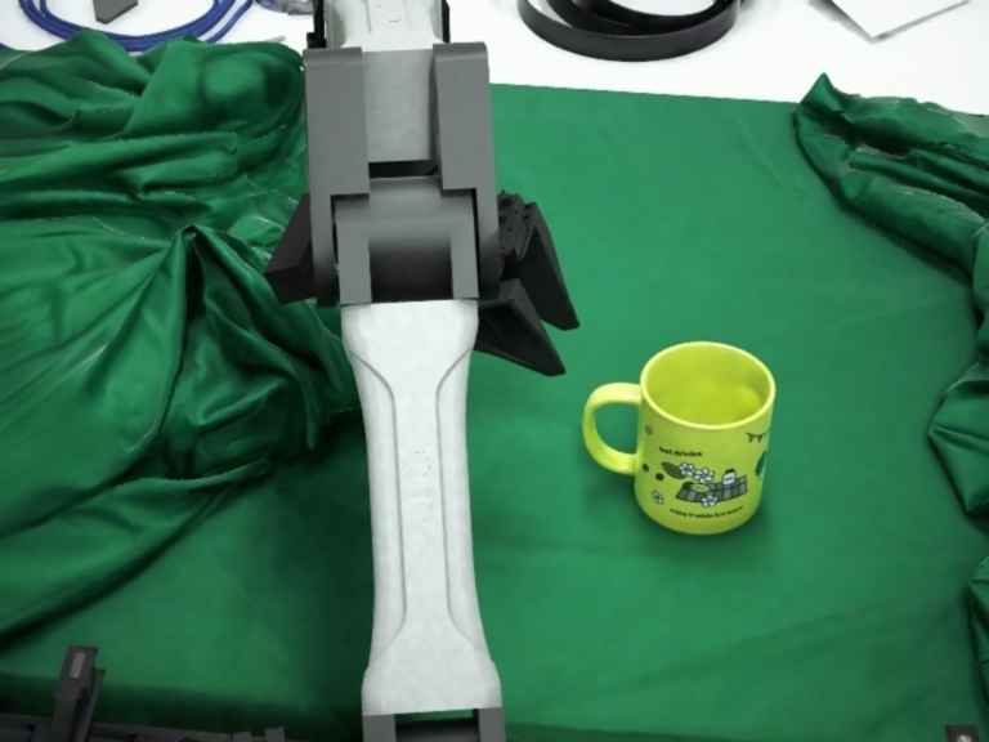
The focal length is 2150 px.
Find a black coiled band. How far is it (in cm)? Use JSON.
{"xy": [647, 43], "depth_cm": 188.0}
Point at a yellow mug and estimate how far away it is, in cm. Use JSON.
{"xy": [719, 463], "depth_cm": 135.9}
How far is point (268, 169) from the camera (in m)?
1.69
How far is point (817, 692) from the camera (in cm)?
129.7
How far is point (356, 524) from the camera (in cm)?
140.4
